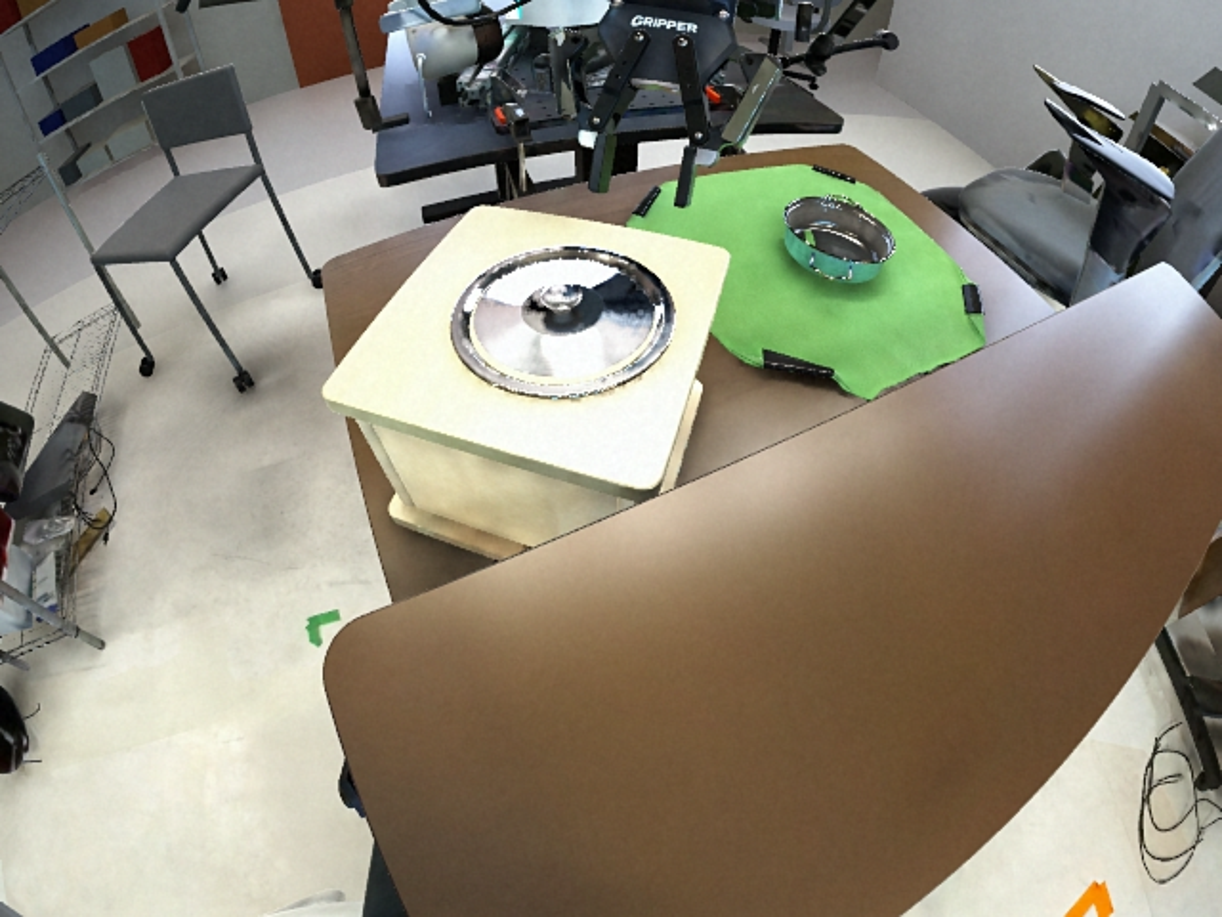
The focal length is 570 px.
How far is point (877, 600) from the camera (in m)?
0.156
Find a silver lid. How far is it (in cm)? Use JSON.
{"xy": [596, 312], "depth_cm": 23.9}
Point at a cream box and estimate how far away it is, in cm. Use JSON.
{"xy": [505, 457], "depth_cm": 20.6}
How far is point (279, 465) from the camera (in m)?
1.175
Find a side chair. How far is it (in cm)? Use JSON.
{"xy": [189, 109], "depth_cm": 101.8}
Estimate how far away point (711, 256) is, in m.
0.270
